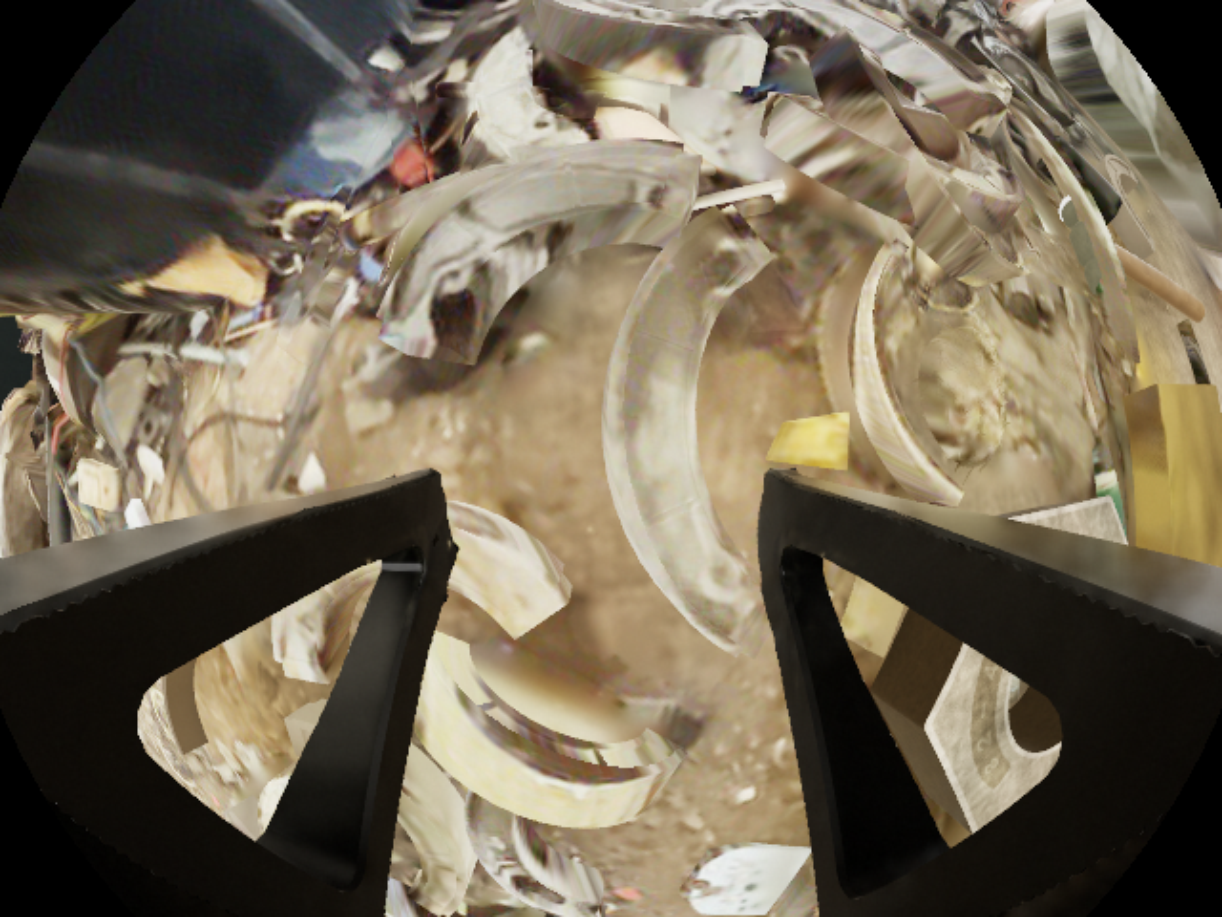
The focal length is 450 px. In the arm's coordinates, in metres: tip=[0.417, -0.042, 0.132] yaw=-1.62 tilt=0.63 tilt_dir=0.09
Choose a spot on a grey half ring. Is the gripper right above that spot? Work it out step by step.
Grey half ring: pixel (703, 554)
Where the gripper would land: (626, 521)
Offset right in the picture ≈ 0.024 m
Offset up in the picture ≈ -0.011 m
Picture right, in the arm's axes = (cos(yaw), sin(yaw)) = (cos(-1.62), sin(-1.62)) = (-0.049, -0.999)
Picture up, in the arm's axes = (-sin(yaw), cos(yaw)) = (0.999, -0.049)
Move = offset right × picture right + offset up × picture up = 0.024 × (-0.049, -0.999) + (-0.011) × (0.999, -0.049) = (-0.012, -0.023) m
New position = tip + move = (0.417, -0.042) + (-0.012, -0.023) = (0.405, -0.065) m
Distance to move = √((-0.012)² + (-0.023)²) = 0.026 m
Lined up (within 0.02 m)? 0.026 ≥ 0.02, so no
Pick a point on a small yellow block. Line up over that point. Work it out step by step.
Small yellow block: pixel (806, 442)
Where the gripper would land: (626, 521)
Offset right in the picture ≈ 0.065 m
Offset up in the picture ≈ 0.028 m
Picture right, in the arm's axes = (cos(yaw), sin(yaw)) = (cos(-1.62), sin(-1.62)) = (-0.049, -0.999)
Picture up, in the arm's axes = (-sin(yaw), cos(yaw)) = (0.999, -0.049)
Move = offset right × picture right + offset up × picture up = 0.065 × (-0.049, -0.999) + 0.028 × (0.999, -0.049) = (0.025, -0.066) m
New position = tip + move = (0.417, -0.042) + (0.025, -0.066) = (0.442, -0.108) m
Distance to move = √(0.025² + (-0.066)²) = 0.071 m
Lined up before moving (within 0.02 m)? 0.071 ≥ 0.02, so no
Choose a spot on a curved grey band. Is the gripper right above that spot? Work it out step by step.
Curved grey band: pixel (650, 54)
Where the gripper would land: (626, 521)
Offset right in the picture ≈ 0.013 m
Offset up in the picture ≈ 0.156 m
Picture right, in the arm's axes = (cos(yaw), sin(yaw)) = (cos(-1.62), sin(-1.62)) = (-0.049, -0.999)
Picture up, in the arm's axes = (-sin(yaw), cos(yaw)) = (0.999, -0.049)
Move = offset right × picture right + offset up × picture up = 0.013 × (-0.049, -0.999) + 0.156 × (0.999, -0.049) = (0.155, -0.021) m
New position = tip + move = (0.417, -0.042) + (0.155, -0.021) = (0.572, -0.063) m
Distance to move = √(0.155² + (-0.021)²) = 0.156 m
Lined up (within 0.02 m)? 0.156 ≥ 0.02, so no
